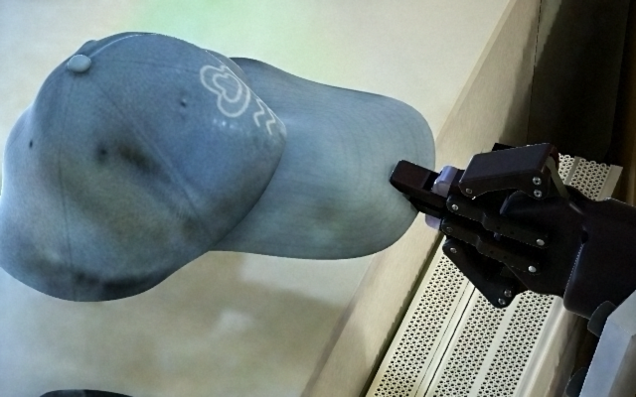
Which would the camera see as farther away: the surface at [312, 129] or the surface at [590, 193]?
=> The surface at [590, 193].
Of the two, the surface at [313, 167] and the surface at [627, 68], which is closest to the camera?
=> The surface at [313, 167].
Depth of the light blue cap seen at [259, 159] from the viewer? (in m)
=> Approx. 1.31 m.
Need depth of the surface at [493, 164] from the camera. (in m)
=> Approx. 1.30 m.
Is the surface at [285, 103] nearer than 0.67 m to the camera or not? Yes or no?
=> No.
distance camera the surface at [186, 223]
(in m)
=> Approx. 1.31 m.
